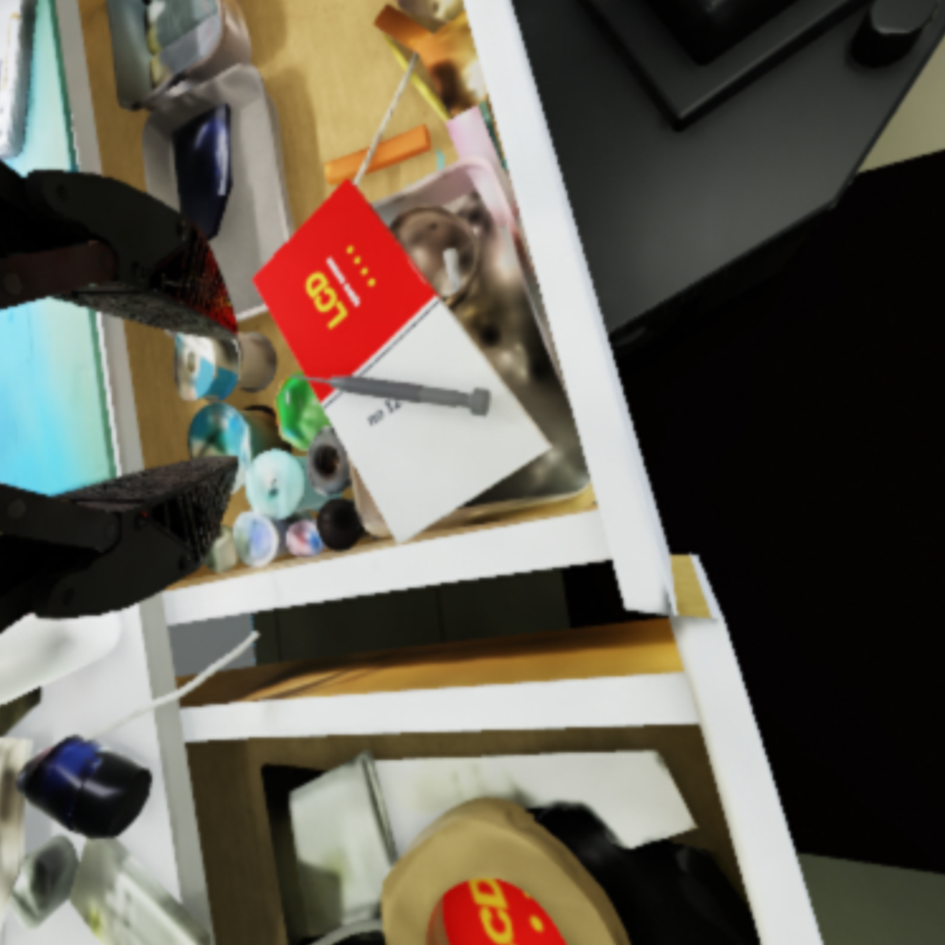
end effector approach distance the brown tape roll @ (x=416, y=877) ... 7.0 cm.
TCP centering move for pixel (x=487, y=168) ... Right: 10.1 cm / up: 11.4 cm.
the brown tape roll @ (x=416, y=877) left-right relation to gripper ... Right.
gripper lateral delta to the tray @ (x=130, y=72) ... Left: 17.6 cm.
forward distance from the jaw tips along the approach axis to the tray @ (x=130, y=72) ... 20.0 cm.
pixel (x=95, y=880) left/right of gripper ... Left.
axial distance tip to pixel (x=95, y=880) ... 6.1 cm.
